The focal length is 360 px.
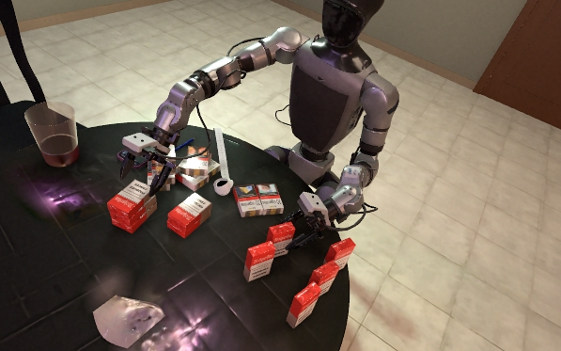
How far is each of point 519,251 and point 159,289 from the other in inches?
82.30

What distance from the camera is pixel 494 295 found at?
1.815m

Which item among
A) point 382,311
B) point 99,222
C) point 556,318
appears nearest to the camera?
point 99,222

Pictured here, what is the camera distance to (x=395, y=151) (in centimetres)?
254.6

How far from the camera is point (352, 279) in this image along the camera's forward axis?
5.675ft

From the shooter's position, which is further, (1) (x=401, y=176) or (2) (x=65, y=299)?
(1) (x=401, y=176)

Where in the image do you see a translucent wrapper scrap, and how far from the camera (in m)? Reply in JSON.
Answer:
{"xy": [112, 318], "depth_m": 0.664}

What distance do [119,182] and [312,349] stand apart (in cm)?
61.7

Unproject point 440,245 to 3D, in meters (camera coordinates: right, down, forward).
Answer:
(0.878, 0.382, 1.990)

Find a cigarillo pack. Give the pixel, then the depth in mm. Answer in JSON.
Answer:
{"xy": [139, 193], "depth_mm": 819}

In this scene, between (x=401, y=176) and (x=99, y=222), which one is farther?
(x=401, y=176)

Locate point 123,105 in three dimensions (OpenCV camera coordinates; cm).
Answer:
(-104.5, -46.3, 238.0)

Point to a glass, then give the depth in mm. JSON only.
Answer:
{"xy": [63, 151], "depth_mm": 891}

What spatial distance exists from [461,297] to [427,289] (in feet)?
0.570

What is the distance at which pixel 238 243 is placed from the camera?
854 millimetres

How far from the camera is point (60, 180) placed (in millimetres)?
891

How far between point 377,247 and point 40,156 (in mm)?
1550

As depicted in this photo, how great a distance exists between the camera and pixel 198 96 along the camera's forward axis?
81.7cm

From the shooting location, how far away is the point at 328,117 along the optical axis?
93.8 cm

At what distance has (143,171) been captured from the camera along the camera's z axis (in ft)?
3.173

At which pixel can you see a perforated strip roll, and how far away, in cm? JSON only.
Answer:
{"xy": [225, 188], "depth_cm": 93.5}
